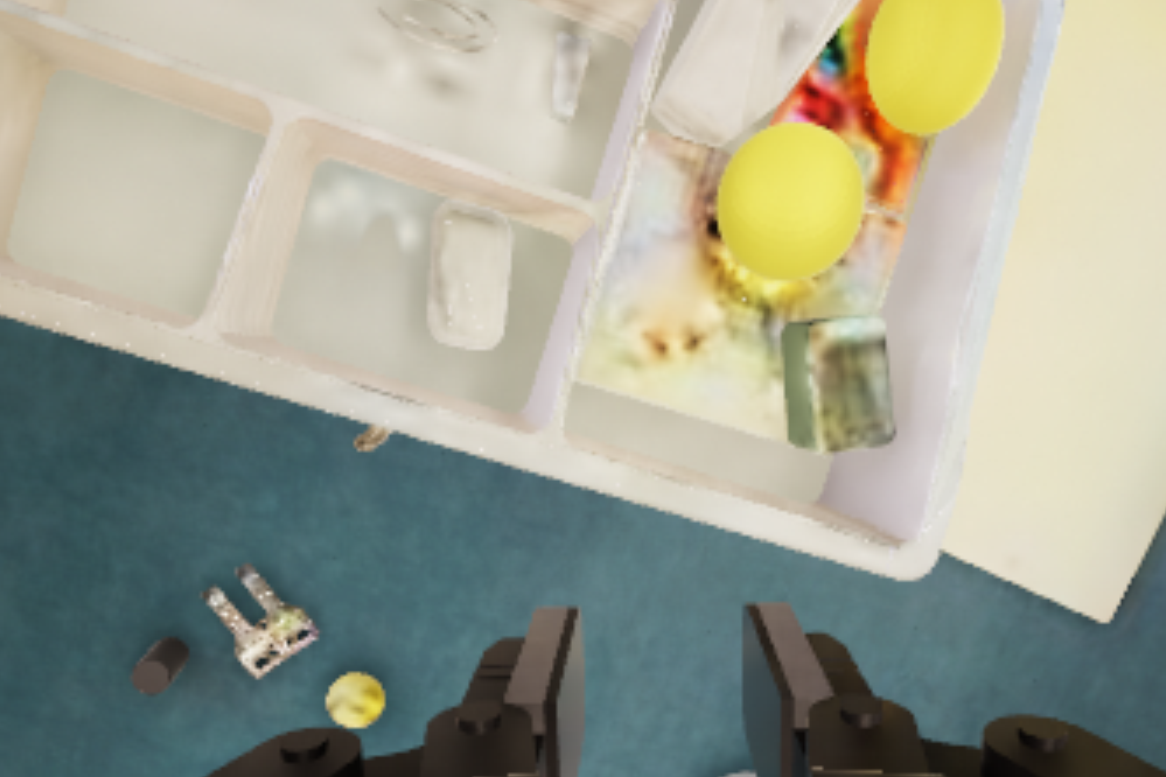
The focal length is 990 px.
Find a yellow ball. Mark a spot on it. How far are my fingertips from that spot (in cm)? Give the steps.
Where the fingertips would meet: at (663, 680), depth ≈ 15.2 cm
Yellow ball: at (821, 204), depth ≈ 20.1 cm
Forward = object depth − fingertip depth = 20.1 − 15.2 = 4.9 cm
Right of the fingertips ≈ 3.3 cm
Down from the fingertips ≈ -8.7 cm
Total distance = √(forward² + right² + down²) = √(4.9² + 3.3² + (-8.7)²) = 10.5 cm
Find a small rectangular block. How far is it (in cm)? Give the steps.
Position in the image: (817, 355)
Opposite edges: (830, 315), (842, 451)
Size in pixels = √((842 − 830)² + (451 − 315)²) = 137 px
Physical size ≈ 3.0 cm
Depth = focal length × physical size ÷ size in pixels = 990 × 3.0 ÷ 137 = 21.7 cm
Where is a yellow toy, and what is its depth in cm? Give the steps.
Position in the image: (954, 5)
Opposite edges: (882, 2), (1001, 54)
Size in pixels = √((1001 − 882)² + (54 − 2)²) = 130 px
Physical size ≈ 2.7 cm
Depth = focal length × physical size ÷ size in pixels = 990 × 2.7 ÷ 130 = 20.6 cm
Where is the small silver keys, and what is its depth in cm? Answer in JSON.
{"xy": [278, 614], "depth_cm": 42.2}
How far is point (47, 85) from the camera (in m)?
0.22
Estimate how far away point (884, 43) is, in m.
0.21
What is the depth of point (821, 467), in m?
0.26
